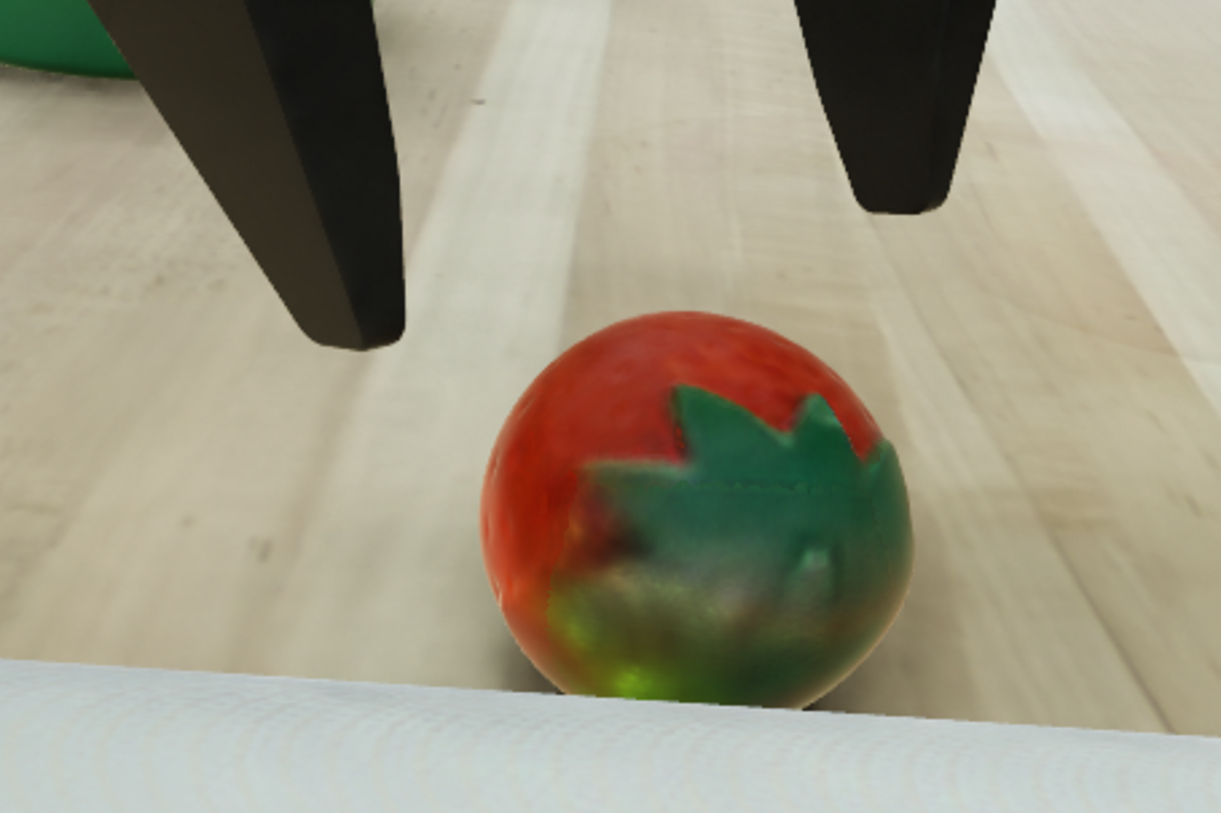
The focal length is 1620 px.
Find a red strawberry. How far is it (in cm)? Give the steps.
Position in the image: (605, 511)
Opposite edges: (480, 493), (911, 521)
Size in pixels = sqrt((911 - 480)**2 + (521 - 493)**2) = 432 px
Actual size ~ 4.3 cm
Depth = focal length * actual size / size in pixels = 1620 * 4.3 / 432 = 16.1 cm
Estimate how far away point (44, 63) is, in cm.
32.2
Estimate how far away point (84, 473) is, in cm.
19.9
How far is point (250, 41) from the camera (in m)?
0.121
